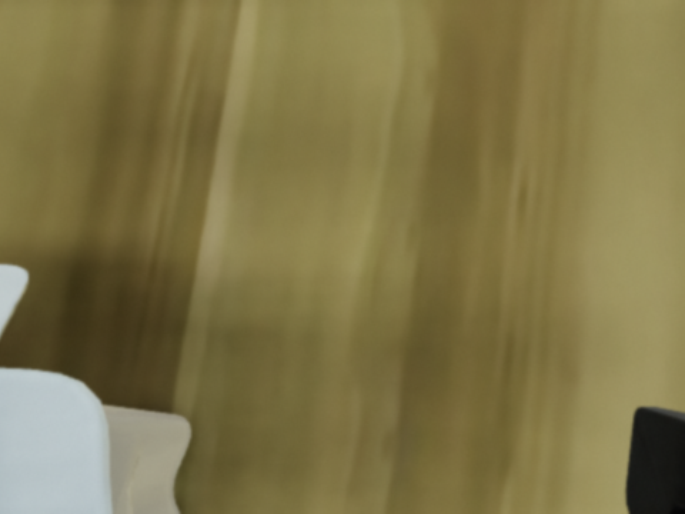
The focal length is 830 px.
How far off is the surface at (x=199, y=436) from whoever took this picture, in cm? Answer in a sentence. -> The distance between the lens and the surface at (x=199, y=436) is 29.9 centimetres.
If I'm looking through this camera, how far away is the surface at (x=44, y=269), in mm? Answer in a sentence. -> The camera is separated from the surface at (x=44, y=269) by 310 millimetres.
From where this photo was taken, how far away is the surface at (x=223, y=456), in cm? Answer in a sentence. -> The range from the camera to the surface at (x=223, y=456) is 29.7 centimetres.
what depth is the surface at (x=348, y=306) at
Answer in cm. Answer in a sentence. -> The estimated depth of the surface at (x=348, y=306) from the camera is 30.7 centimetres.
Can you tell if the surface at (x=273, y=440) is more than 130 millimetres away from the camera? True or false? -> True
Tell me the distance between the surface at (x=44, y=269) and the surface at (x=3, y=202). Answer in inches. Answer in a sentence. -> The real-world distance between the surface at (x=44, y=269) and the surface at (x=3, y=202) is approximately 1.2 inches.
